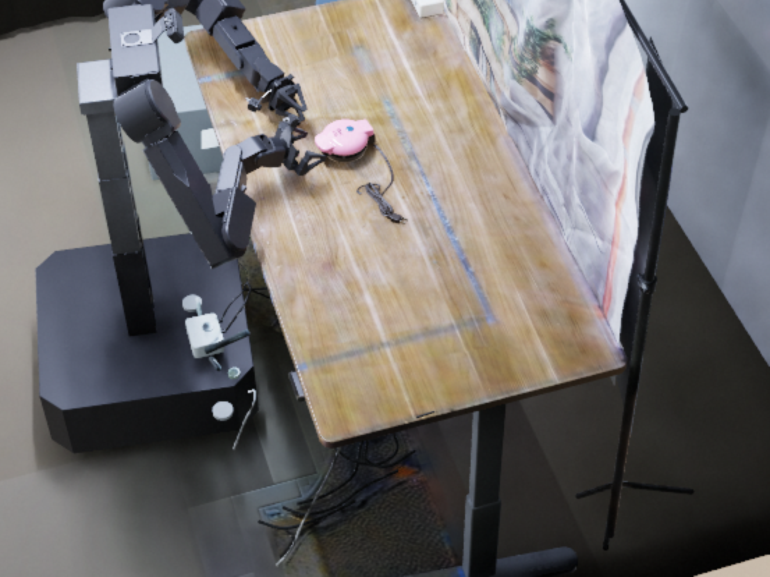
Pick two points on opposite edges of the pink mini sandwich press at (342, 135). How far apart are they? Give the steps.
Real size ≈ 12.1 cm
Edge pixels: (331, 122), (361, 156)
Apparent size = √((361 - 331)² + (156 - 122)²) = 45 px
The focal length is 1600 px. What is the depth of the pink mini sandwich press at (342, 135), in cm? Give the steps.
Distance from the camera = focal length · real size / apparent size = 1600 · 12.1 / 45 = 430.2 cm
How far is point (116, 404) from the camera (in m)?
4.471
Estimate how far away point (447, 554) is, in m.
4.392
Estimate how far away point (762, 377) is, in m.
4.754
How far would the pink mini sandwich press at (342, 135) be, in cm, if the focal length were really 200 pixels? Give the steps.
Distance from the camera = focal length · real size / apparent size = 200 · 12.1 / 45 = 53.8 cm
